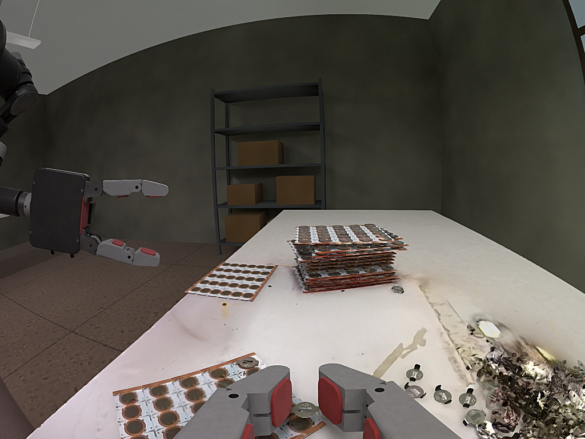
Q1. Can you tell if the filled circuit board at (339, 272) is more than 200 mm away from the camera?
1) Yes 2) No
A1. 1

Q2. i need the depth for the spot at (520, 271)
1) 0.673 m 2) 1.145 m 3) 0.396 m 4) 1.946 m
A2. 3

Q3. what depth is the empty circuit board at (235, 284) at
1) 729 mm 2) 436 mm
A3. 2

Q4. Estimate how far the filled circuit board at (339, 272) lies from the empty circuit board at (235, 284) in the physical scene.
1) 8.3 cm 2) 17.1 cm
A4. 2

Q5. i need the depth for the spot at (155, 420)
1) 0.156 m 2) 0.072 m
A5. 1

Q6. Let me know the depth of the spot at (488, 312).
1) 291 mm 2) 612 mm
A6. 1

